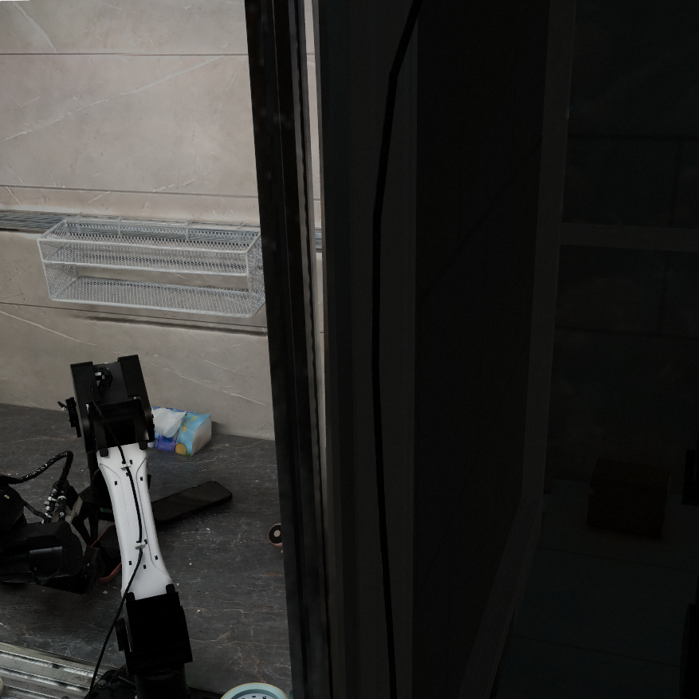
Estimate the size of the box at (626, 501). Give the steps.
Actual size ≈ 11.5 cm
Opposite edges: (622, 532), (633, 463)
Size in pixels = √((633 - 622)² + (532 - 463)²) = 70 px
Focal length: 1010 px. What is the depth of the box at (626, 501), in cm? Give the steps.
Distance from the camera = focal length · actual size / size in pixels = 1010 · 11.5 / 70 = 165.9 cm
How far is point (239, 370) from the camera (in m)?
2.021
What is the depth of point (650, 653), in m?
1.378
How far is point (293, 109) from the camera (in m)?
0.663
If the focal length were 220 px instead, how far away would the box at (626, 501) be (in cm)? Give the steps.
Distance from the camera = focal length · actual size / size in pixels = 220 · 11.5 / 70 = 36.1 cm
